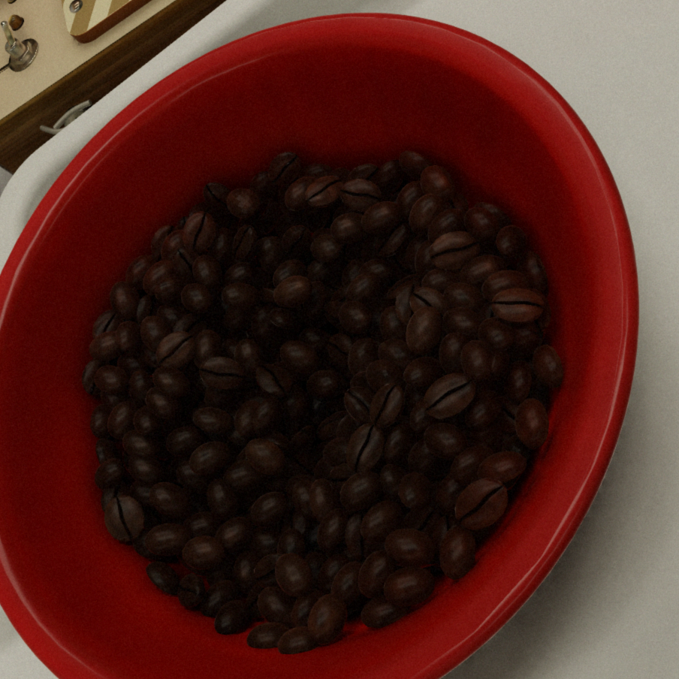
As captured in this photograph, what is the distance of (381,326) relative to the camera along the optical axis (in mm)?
211

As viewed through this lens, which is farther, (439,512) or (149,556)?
(149,556)

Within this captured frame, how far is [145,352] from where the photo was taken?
0.232 m

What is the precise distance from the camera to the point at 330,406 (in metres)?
0.227

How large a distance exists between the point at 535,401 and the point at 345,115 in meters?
0.092

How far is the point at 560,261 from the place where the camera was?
0.180 metres

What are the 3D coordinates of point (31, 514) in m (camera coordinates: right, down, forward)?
(-0.074, 0.042, 0.205)

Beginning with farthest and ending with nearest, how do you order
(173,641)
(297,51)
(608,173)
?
1. (297,51)
2. (173,641)
3. (608,173)

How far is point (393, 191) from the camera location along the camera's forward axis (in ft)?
0.746

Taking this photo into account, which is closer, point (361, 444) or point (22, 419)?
point (361, 444)

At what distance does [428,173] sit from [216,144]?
6.0cm

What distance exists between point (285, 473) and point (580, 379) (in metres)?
0.089

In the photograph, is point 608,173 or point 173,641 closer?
point 608,173

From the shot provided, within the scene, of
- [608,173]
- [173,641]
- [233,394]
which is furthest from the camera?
[233,394]

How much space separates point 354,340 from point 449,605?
0.288 feet

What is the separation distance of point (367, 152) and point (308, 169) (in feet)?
0.058

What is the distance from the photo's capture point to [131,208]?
236mm

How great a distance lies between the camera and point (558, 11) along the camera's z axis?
0.811 feet

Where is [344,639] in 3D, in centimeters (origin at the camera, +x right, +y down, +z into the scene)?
(0.1, 6.4, 18.1)

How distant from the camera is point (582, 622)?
18.8 cm

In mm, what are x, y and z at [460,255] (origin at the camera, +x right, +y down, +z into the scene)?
(28, -20, 202)

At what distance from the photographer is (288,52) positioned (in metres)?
0.211
